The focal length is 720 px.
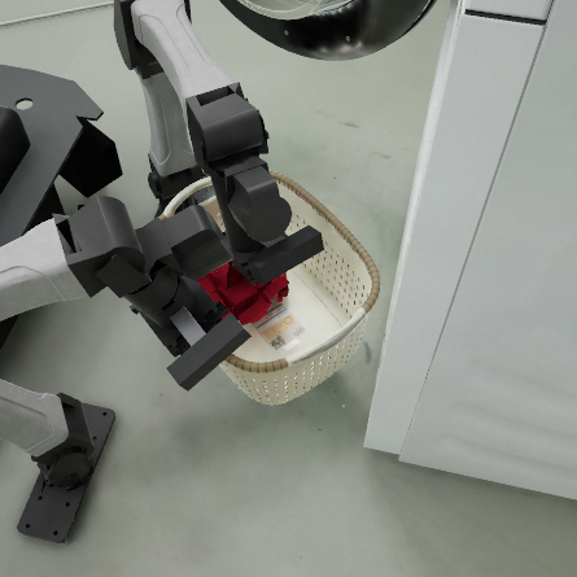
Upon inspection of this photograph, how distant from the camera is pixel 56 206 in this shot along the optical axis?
117.2cm

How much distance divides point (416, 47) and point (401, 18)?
0.58 meters

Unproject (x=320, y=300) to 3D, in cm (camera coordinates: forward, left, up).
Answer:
(105.8, -4.8, -1.7)

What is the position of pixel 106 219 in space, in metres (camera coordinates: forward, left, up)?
(0.668, 0.168, 0.063)

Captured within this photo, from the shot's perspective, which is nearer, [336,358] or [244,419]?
[336,358]

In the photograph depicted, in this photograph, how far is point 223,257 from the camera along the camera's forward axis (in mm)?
729

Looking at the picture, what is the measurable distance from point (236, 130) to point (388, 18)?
1.290 ft

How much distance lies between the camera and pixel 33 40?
1.59m

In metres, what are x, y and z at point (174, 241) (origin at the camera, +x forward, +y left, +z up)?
(0.705, 0.111, 0.046)

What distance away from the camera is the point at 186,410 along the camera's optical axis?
42.85 inches

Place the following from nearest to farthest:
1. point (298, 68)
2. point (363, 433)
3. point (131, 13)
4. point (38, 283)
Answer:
point (38, 283)
point (131, 13)
point (363, 433)
point (298, 68)

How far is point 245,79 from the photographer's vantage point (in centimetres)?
152.7

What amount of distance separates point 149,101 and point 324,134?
1.556ft

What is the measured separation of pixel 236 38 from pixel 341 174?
18.22 inches

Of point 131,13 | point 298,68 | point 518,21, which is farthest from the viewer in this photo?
point 298,68

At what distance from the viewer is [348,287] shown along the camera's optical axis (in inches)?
39.46

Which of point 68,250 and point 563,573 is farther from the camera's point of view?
point 563,573

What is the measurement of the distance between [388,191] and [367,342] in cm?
33.6

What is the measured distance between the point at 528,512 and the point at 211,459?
1.495 feet

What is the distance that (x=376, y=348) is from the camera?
115.6cm

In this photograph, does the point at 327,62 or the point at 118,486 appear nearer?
the point at 118,486

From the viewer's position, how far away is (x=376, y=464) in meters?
1.04

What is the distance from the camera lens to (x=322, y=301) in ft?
3.47
